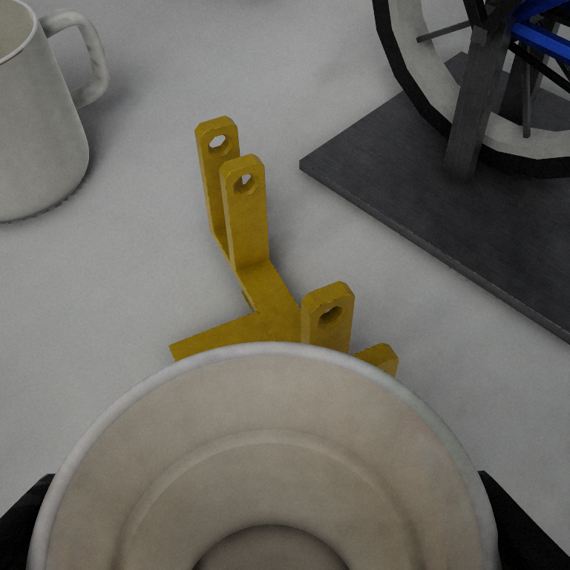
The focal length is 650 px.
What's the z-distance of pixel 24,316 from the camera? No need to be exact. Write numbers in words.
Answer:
Thirty-two centimetres.
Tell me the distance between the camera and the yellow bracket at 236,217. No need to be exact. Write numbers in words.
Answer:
Twenty-nine centimetres.
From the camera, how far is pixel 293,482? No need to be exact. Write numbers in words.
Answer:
Sixteen centimetres.
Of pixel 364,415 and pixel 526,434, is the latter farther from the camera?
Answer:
Yes.
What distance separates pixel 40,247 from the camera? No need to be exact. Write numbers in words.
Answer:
Thirty-five centimetres.
